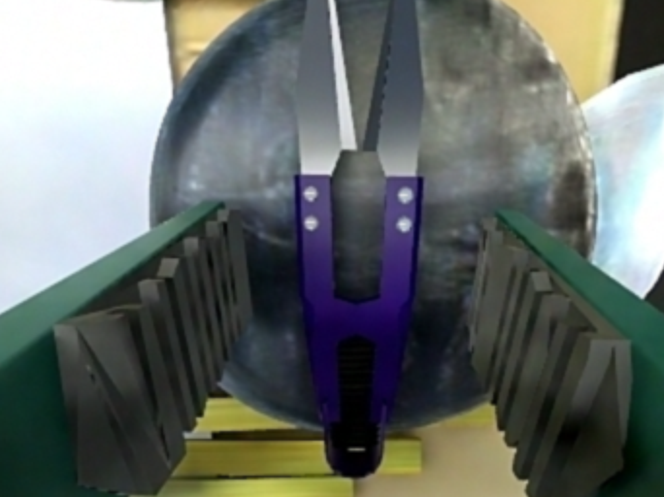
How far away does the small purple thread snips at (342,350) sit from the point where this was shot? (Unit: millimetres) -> The depth is 84 millimetres.
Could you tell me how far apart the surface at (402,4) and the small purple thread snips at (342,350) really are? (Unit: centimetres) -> 6.9 centimetres or so.
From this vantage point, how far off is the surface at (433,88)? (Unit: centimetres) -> Approximately 8.2 centimetres.
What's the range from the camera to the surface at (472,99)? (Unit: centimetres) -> Its depth is about 8.2 centimetres.
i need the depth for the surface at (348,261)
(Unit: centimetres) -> Roughly 8.8 centimetres.
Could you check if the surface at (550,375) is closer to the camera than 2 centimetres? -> nope
